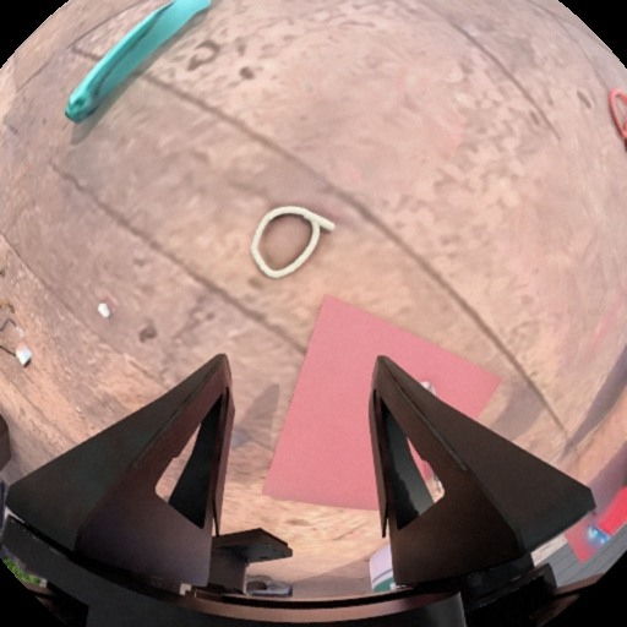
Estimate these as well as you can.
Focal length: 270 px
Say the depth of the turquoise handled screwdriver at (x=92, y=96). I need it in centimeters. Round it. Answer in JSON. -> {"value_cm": 11}
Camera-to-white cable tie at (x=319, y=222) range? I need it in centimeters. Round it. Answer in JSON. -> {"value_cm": 16}
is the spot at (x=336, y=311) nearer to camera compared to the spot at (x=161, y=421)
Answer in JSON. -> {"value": false}
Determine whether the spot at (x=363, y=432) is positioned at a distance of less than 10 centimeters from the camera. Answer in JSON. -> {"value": false}
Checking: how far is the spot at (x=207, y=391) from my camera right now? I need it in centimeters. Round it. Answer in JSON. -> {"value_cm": 7}
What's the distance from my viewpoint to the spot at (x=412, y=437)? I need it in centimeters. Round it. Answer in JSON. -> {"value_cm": 6}
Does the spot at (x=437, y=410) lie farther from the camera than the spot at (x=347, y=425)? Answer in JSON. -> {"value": false}
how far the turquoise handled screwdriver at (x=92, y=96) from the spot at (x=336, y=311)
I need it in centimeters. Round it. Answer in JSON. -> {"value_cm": 25}
